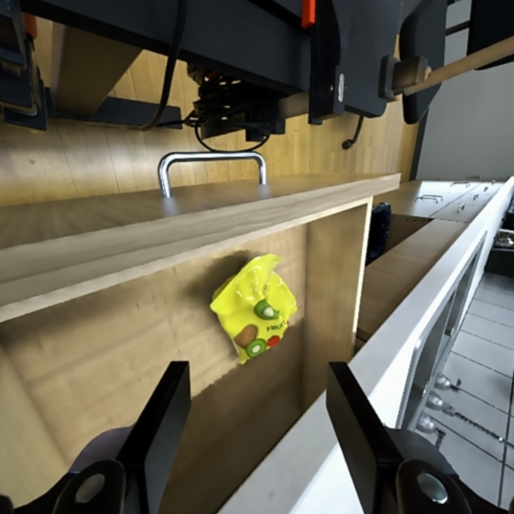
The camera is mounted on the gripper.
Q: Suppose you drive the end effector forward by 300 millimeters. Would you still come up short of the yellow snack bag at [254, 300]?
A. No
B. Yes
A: A. No
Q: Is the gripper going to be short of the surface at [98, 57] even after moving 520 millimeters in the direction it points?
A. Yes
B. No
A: B. No
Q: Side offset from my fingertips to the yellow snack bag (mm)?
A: Left: 2 millimeters.
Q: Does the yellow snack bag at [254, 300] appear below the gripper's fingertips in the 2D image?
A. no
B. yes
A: A. no
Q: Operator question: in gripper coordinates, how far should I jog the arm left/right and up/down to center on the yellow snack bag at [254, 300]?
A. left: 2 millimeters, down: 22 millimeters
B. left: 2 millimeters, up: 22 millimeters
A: A. left: 2 millimeters, down: 22 millimeters
